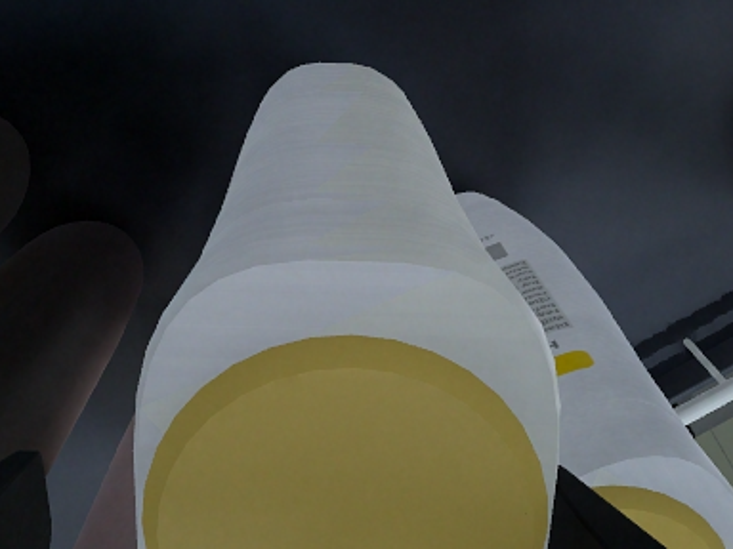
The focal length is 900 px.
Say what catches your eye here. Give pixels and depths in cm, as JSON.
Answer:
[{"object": "white bottle", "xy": [338, 235], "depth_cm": 9.2}]

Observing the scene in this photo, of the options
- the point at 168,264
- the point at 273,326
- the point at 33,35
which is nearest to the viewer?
the point at 273,326

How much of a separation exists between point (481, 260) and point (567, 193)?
224mm

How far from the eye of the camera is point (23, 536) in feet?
0.337

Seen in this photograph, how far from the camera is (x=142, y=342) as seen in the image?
12.54 inches

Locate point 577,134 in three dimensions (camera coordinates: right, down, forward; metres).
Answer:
(0.070, -0.046, 0.302)

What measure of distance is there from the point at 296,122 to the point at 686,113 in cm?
19.5

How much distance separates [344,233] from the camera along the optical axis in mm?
92

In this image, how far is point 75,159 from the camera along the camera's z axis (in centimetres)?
29.6

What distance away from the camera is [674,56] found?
0.969ft

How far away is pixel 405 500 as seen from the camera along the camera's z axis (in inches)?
3.59

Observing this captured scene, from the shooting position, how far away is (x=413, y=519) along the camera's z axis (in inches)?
3.62

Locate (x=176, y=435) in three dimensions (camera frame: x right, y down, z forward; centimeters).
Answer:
(-1.9, 1.6, 8.9)

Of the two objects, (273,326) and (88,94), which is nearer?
(273,326)

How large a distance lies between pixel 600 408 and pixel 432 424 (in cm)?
6.6

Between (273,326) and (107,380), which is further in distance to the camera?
(107,380)

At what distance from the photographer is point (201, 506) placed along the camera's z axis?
90 mm
